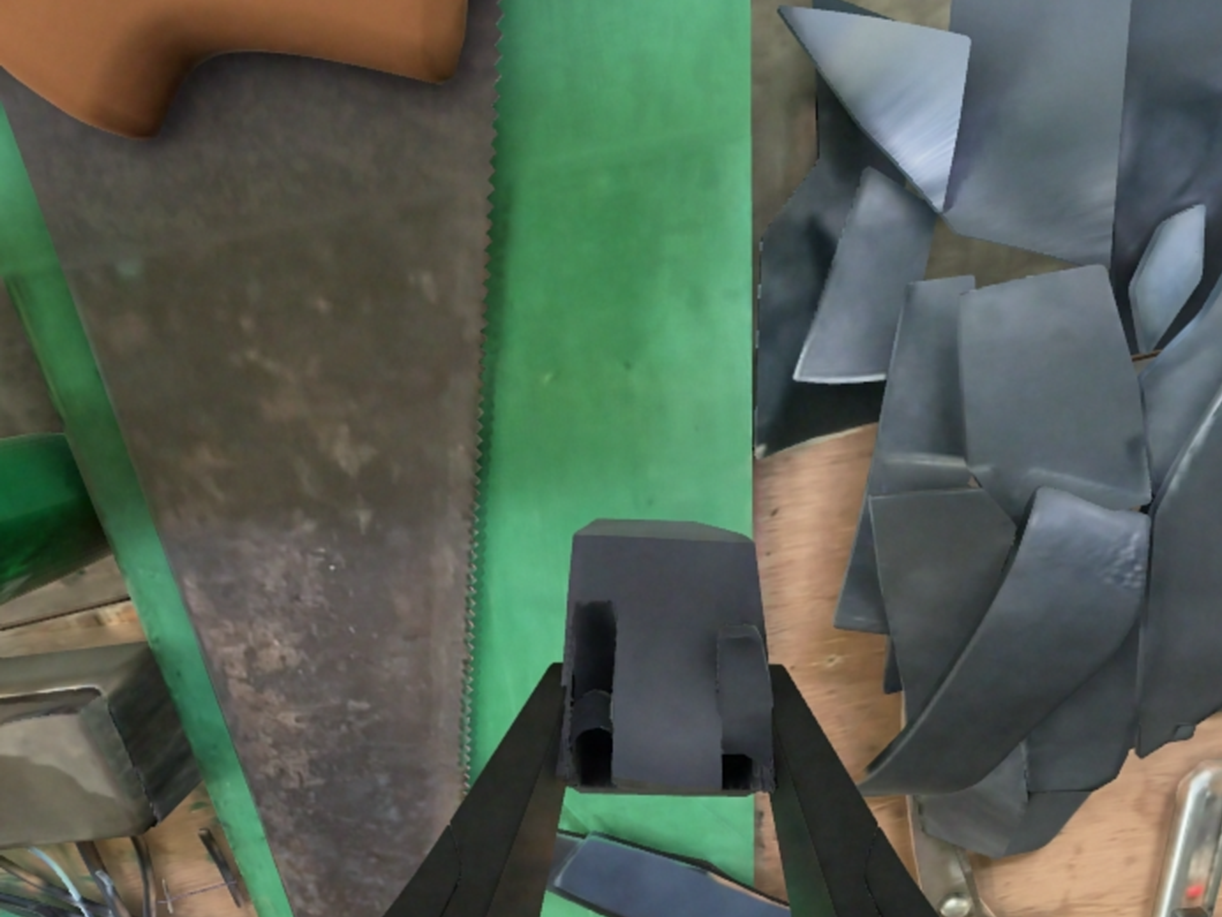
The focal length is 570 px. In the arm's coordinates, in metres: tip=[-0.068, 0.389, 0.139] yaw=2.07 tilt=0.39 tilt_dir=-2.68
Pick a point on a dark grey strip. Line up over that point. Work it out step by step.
Dark grey strip: at (1051, 635)
Spot straight below the gripper: (664, 524)
Error right in the image ≈ 0.107 m
Error up in the image ≈ -0.013 m
Image right, in the arm's axes = (cos(yaw), sin(yaw)) = (cos(2.07), sin(2.07)) = (-0.479, 0.878)
Image up, in the arm's axes = (-sin(yaw), cos(yaw)) = (-0.878, -0.479)
Move = error right × image right + error up × image up = 0.107 × (-0.479, 0.878) + (-0.013) × (-0.878, -0.479) = (-0.040, 0.100) m
New position = tip + move = (-0.068, 0.389) + (-0.040, 0.100) = (-0.108, 0.489) m
Length of the move = √((-0.040)² + 0.100²) = 0.108 m
Lined up before the move (within 0.02 m)? 0.108 ≥ 0.02, so no
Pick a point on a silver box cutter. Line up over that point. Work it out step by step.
Silver box cutter: at (1194, 850)
Spot straight below the gripper: (664, 524)
Error right in the image ≈ 0.235 m
Error up in the image ≈ -0.156 m
Image right, in the arm's axes = (cos(yaw), sin(yaw)) = (cos(2.07), sin(2.07)) = (-0.479, 0.878)
Image up, in the arm's axes = (-sin(yaw), cos(yaw)) = (-0.878, -0.479)
Move = error right × image right + error up × image up = 0.235 × (-0.479, 0.878) + (-0.156) × (-0.878, -0.479) = (0.024, 0.281) m
New position = tip + move = (-0.068, 0.389) + (0.024, 0.281) = (-0.044, 0.670) m
Length of the move = √(0.024² + 0.281²) = 0.282 m
Lined up before the move (within 0.02 m)? 0.282 ≥ 0.02, so no
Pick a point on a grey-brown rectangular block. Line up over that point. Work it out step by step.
Grey-brown rectangular block: at (156, 739)
Spot straight below the gripper: (664, 524)
Error right in the image ≈ -0.191 m
Error up in the image ≈ -0.081 m
Image right, in the arm's axes = (cos(yaw), sin(yaw)) = (cos(2.07), sin(2.07)) = (-0.479, 0.878)
Image up, in the arm's axes = (-sin(yaw), cos(yaw)) = (-0.878, -0.479)
Move = error right × image right + error up × image up = -0.191 × (-0.479, 0.878) + (-0.081) × (-0.878, -0.479) = (0.163, -0.129) m
New position = tip + move = (-0.068, 0.389) + (0.163, -0.129) = (0.095, 0.260) m
Length of the move = √(0.163² + (-0.129)²) = 0.208 m
Lined up before the move (within 0.02 m)? 0.208 ≥ 0.02, so no
